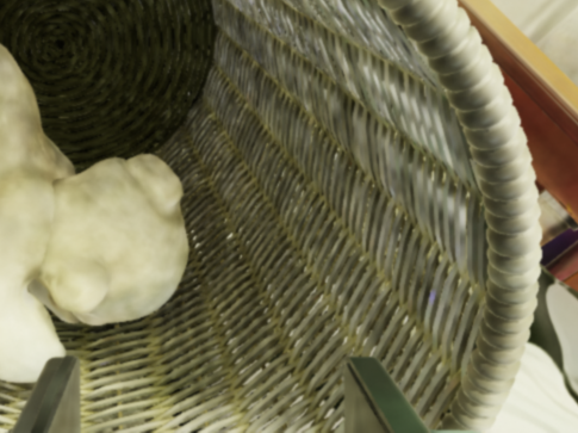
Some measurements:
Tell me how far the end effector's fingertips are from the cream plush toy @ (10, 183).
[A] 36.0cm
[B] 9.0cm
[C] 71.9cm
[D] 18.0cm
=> [D] 18.0cm
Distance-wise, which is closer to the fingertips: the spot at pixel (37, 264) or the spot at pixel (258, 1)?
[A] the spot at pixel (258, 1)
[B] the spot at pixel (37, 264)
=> [B] the spot at pixel (37, 264)
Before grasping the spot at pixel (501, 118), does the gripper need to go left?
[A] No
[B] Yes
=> [A] No
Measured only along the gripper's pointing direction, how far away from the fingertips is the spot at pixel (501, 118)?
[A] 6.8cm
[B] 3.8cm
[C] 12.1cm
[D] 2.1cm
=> [D] 2.1cm
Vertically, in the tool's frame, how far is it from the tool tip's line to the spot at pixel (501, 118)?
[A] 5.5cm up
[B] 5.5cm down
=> [A] 5.5cm up
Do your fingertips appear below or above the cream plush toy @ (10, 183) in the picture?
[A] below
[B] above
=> [A] below
